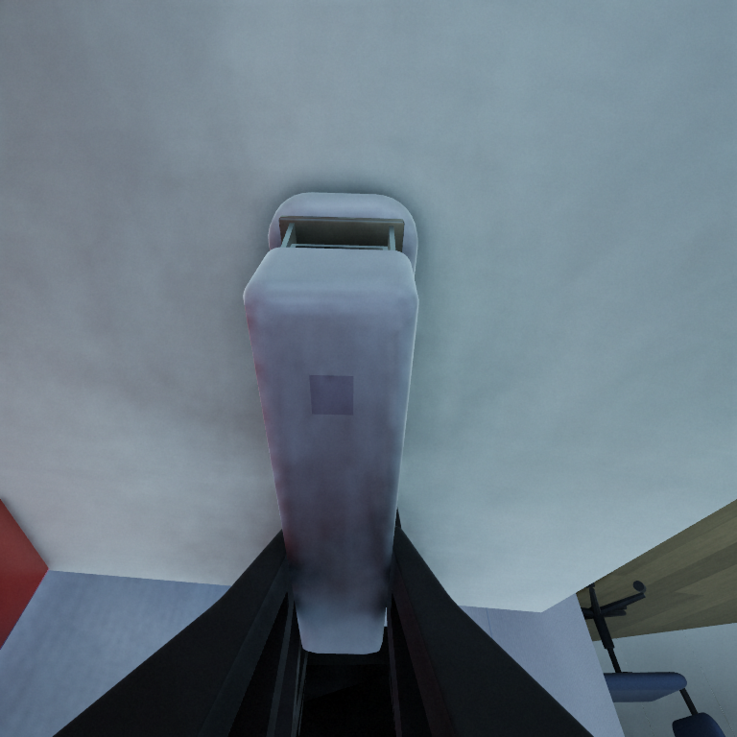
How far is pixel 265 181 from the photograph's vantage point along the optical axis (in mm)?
70

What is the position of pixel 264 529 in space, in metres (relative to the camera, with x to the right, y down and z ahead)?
(-0.042, 0.065, 0.161)

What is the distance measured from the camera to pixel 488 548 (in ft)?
0.569

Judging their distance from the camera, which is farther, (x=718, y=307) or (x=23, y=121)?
(x=718, y=307)

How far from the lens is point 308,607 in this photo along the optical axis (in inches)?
3.67

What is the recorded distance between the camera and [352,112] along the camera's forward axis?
2.49 inches

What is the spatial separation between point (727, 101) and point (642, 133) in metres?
0.012

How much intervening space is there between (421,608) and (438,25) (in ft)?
0.289

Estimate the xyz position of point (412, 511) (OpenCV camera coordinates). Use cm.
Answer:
(1.6, 5.4, 15.1)

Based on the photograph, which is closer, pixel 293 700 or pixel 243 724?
pixel 243 724

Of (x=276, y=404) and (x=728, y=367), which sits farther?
(x=728, y=367)

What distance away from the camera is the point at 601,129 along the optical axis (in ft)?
0.212

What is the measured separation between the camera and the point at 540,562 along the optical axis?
18.4cm

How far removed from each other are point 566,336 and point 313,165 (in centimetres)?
6.7

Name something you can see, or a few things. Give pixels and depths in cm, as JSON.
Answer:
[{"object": "stapler", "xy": [338, 409], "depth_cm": 5.8}]

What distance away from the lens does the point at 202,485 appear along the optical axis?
13.9 centimetres

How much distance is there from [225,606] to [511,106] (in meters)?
0.092

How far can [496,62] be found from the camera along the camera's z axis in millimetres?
59
